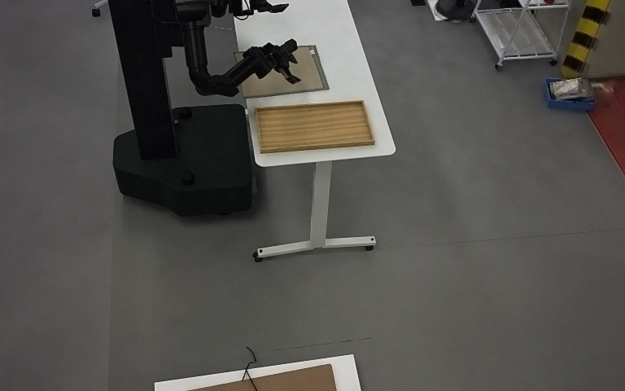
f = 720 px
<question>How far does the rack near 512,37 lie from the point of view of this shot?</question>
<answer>4.52 metres</answer>
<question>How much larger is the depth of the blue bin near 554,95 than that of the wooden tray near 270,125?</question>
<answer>1.38 metres</answer>
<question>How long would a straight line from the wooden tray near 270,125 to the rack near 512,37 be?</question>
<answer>2.13 metres</answer>
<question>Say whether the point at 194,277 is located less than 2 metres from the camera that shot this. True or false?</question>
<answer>false</answer>
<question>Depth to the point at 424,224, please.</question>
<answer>3.82 metres</answer>
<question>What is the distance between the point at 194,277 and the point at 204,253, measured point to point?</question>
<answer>0.15 metres</answer>
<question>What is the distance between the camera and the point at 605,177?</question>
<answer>4.12 metres</answer>
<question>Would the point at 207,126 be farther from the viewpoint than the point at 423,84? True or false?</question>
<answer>false</answer>
